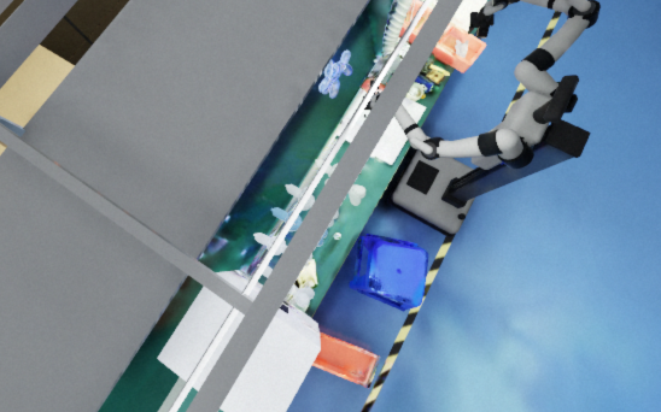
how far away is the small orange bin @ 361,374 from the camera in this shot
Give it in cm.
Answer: 229.4 cm
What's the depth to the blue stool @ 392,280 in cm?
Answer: 196.1 cm
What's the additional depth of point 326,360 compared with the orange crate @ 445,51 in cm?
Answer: 52.3 cm
